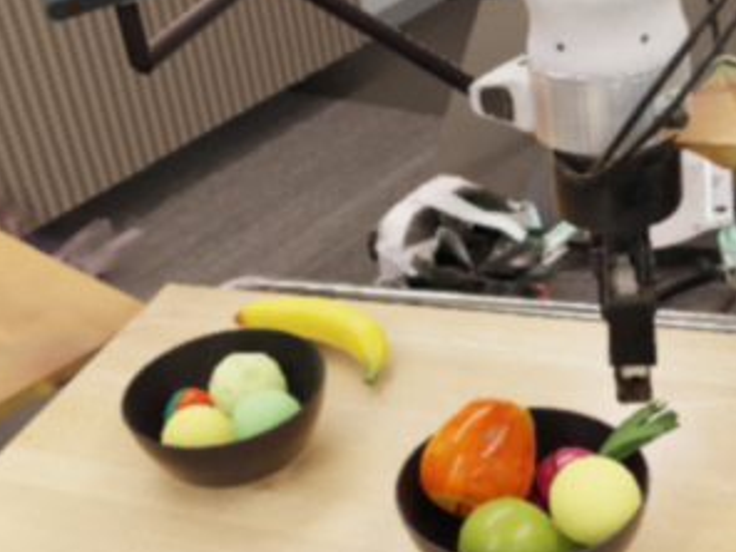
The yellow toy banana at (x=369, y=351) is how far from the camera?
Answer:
117.0 centimetres
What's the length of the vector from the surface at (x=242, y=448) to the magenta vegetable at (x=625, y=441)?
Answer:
28.7 centimetres
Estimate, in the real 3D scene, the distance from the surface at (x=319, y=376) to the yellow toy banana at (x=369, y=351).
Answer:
8.0 centimetres
